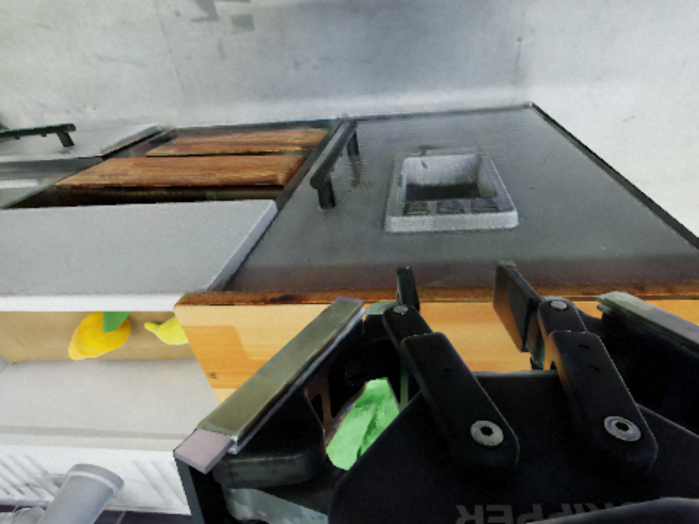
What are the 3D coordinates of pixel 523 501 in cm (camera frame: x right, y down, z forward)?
(3.0, 4.1, 6.1)

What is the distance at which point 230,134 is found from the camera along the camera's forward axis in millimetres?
730

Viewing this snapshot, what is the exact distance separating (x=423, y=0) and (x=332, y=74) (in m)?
0.189

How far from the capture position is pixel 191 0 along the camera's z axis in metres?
0.653

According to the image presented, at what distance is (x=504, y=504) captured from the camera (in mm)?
61

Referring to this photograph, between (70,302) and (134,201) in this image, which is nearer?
(70,302)

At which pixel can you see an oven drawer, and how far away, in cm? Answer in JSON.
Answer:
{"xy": [45, 147], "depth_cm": 66.5}

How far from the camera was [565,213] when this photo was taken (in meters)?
0.297

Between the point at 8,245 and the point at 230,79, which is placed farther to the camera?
the point at 230,79

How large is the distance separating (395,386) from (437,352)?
1.38 inches

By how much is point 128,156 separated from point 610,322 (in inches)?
28.99

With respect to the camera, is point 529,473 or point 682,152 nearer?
point 529,473

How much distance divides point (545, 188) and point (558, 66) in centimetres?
40.7

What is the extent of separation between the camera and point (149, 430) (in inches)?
14.37

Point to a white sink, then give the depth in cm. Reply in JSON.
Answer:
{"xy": [190, 259], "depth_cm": 28.9}

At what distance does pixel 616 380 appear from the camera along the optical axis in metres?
0.077

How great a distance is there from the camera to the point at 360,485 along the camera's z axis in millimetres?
67

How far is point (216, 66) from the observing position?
0.703 m

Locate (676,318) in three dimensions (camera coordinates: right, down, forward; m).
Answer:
(0.094, 0.016, 0.099)
